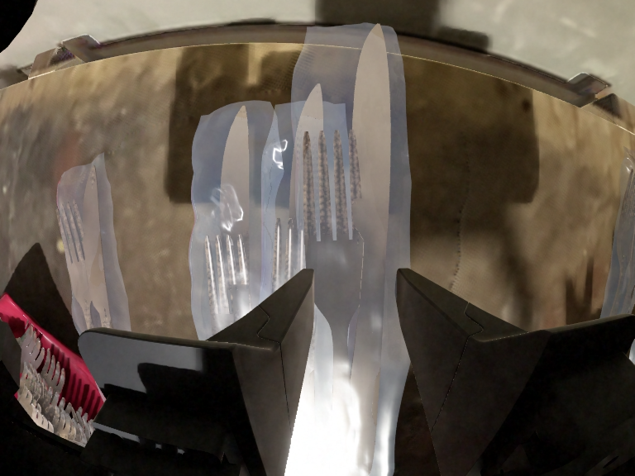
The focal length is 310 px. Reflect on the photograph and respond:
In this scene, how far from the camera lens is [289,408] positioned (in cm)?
7.0

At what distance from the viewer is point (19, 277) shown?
5.91 inches

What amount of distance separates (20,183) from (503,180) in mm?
309

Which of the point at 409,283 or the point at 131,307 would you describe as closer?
the point at 409,283

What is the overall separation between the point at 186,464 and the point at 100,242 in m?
0.148

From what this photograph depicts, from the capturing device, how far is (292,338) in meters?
0.070

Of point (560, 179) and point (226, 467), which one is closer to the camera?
point (226, 467)

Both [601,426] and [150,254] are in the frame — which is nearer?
[601,426]

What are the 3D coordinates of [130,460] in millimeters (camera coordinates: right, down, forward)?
(-30, 36, 35)

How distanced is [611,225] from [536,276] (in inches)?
3.07

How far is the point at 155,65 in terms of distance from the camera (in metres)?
0.144

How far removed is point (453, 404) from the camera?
0.062m

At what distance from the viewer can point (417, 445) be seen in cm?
14.7

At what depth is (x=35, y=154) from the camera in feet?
0.483

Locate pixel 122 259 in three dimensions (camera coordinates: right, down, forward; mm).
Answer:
(-106, 11, 147)

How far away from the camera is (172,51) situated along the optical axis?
143mm

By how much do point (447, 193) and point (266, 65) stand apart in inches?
4.42
